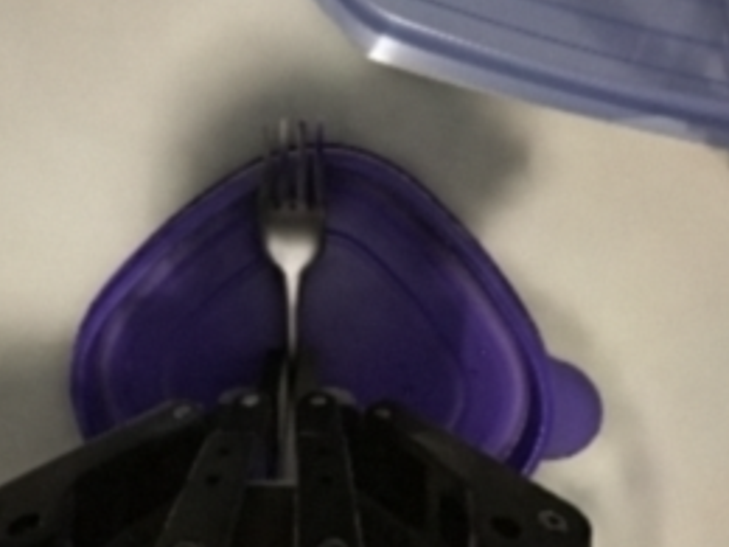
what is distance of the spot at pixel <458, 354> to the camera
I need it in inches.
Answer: 7.7
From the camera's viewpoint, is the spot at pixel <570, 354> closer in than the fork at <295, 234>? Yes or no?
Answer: no
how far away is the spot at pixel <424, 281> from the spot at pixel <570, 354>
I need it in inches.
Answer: 2.6
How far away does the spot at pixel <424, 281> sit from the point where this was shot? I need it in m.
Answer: 0.186
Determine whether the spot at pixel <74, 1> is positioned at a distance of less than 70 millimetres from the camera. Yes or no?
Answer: no
